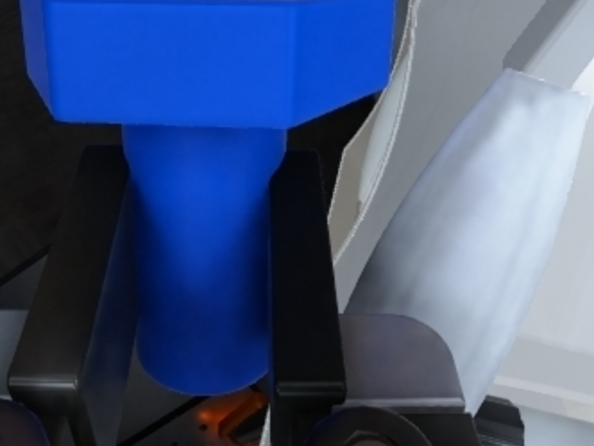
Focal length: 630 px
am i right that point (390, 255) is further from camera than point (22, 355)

yes

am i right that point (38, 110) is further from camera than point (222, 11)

yes

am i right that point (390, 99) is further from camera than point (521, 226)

yes

